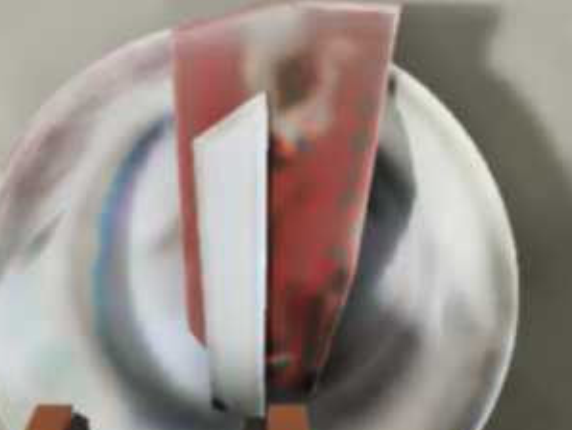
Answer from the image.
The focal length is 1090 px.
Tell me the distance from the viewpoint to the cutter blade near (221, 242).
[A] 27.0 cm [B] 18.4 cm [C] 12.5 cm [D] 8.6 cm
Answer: B
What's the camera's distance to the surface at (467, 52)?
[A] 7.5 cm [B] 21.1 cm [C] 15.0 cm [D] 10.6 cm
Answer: B
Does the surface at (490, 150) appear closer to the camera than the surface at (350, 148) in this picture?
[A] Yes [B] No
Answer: B
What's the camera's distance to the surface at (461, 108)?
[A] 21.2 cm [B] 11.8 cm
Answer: A
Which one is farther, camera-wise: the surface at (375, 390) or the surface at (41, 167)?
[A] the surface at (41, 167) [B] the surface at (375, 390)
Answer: B
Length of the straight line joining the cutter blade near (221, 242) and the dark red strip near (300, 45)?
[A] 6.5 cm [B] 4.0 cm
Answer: B
